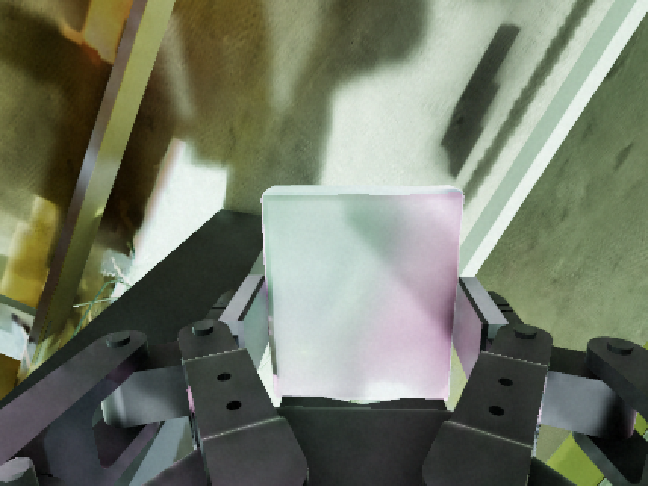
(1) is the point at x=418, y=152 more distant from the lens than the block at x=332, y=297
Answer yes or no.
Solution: yes
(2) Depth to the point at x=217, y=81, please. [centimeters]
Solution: 98.9 cm
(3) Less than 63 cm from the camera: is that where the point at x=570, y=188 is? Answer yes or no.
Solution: no
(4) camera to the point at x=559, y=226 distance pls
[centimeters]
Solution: 104.4 cm
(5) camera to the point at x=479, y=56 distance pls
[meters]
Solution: 0.947 m
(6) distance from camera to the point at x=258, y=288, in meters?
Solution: 0.139 m
